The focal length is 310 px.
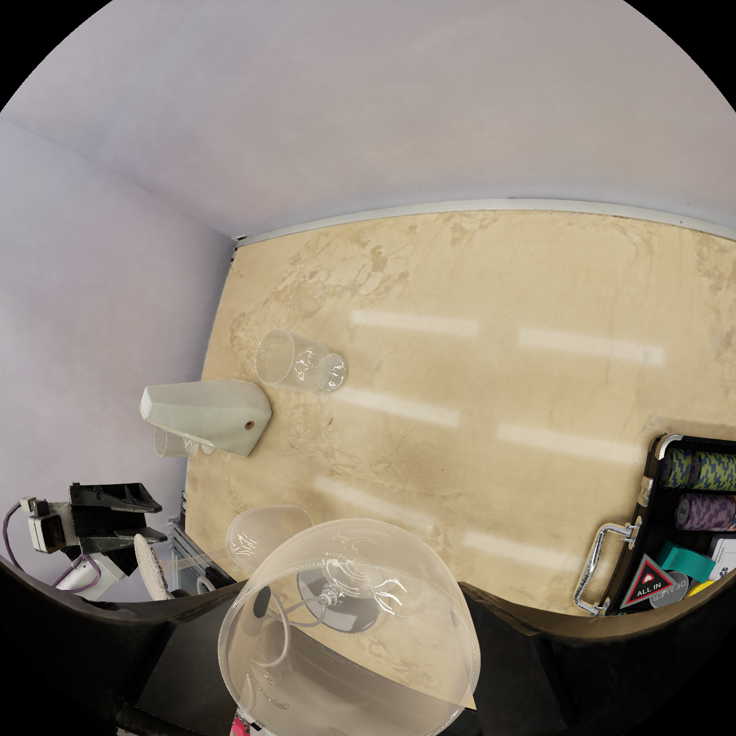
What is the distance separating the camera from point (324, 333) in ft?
1.509

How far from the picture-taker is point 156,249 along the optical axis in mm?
526

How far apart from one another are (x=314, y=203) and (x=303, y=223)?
80 millimetres

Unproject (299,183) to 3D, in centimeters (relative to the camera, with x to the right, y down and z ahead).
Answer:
(-11.3, -30.4, 43.7)

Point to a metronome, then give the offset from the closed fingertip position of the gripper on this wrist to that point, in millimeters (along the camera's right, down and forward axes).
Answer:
(223, 402), offset (-209, -31, 324)

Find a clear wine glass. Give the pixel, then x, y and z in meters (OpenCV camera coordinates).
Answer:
(353, 617), at (-0.007, 0.124, 0.118)

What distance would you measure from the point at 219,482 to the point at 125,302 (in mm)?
419

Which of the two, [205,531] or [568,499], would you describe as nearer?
[568,499]

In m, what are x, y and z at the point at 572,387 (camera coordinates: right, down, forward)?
(0.219, 0.021, 0.281)

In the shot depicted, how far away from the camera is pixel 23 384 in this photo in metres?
0.311

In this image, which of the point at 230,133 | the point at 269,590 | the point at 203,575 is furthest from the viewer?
the point at 203,575

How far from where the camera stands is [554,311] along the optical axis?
0.303 metres

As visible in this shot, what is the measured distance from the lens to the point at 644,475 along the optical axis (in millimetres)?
209

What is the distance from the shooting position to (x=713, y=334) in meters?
0.191

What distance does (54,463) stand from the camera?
1.203ft

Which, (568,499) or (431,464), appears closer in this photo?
(568,499)

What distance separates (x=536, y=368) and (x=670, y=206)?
319 millimetres

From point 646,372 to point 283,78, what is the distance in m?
0.513

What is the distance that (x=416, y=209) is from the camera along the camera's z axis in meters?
0.441
